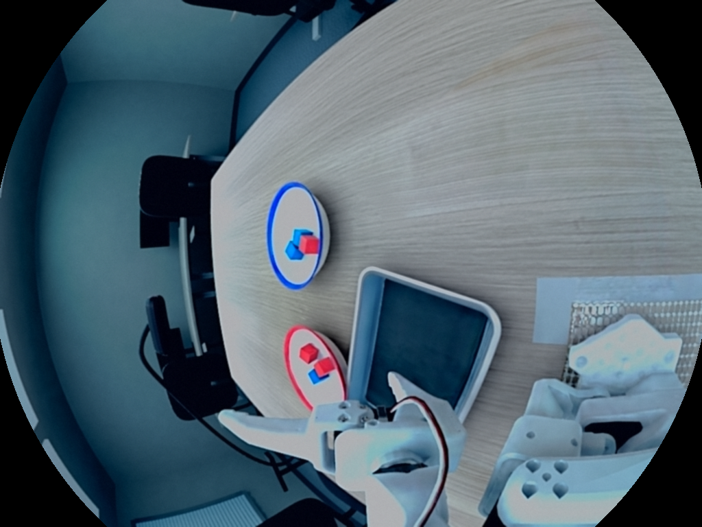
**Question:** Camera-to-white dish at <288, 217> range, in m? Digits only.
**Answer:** 0.356

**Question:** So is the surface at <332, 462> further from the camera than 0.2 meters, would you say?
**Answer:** no

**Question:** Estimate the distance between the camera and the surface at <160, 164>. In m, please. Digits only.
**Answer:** 1.239

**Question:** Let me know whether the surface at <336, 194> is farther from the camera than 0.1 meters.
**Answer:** yes

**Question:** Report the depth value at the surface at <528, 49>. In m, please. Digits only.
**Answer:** 0.109

